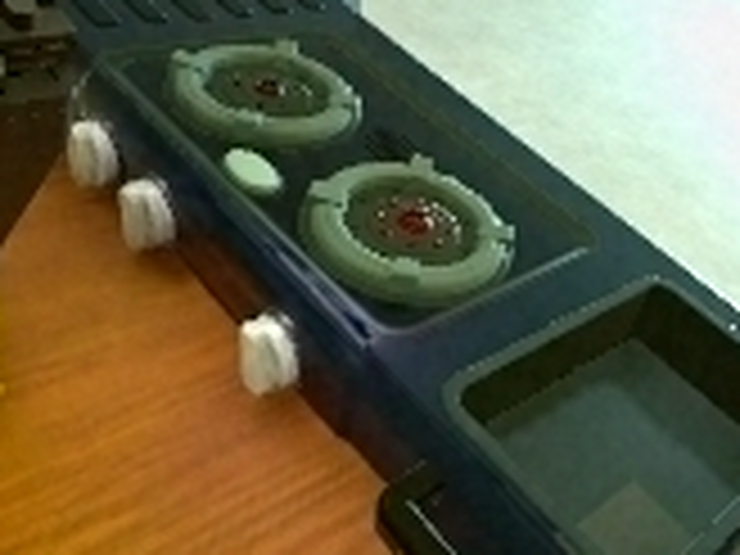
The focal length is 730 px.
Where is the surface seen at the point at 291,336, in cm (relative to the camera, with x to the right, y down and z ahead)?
(-2.2, 2.3, 28.2)

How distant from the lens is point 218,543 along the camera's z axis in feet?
0.830

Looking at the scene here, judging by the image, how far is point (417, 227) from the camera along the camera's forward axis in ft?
1.036

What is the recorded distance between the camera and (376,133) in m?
0.378

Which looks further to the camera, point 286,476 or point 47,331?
point 47,331

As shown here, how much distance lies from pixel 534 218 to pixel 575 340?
7.4 centimetres

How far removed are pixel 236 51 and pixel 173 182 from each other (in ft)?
0.335

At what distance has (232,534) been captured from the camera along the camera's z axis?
25.6 centimetres

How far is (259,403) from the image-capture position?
297mm

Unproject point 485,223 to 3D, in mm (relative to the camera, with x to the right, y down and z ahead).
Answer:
(57, -23, 322)

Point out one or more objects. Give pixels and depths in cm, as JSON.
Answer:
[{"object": "dark toy stove", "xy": [489, 363], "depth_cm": 26.5}]

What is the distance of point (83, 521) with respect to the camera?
0.841ft

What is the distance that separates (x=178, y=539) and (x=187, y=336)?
3.52 inches

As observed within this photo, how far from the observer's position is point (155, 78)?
1.255 feet

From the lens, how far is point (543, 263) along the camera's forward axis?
318 millimetres

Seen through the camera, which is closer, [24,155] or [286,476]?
[24,155]

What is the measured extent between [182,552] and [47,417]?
72 millimetres

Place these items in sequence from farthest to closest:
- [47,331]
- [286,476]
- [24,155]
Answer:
[47,331], [286,476], [24,155]
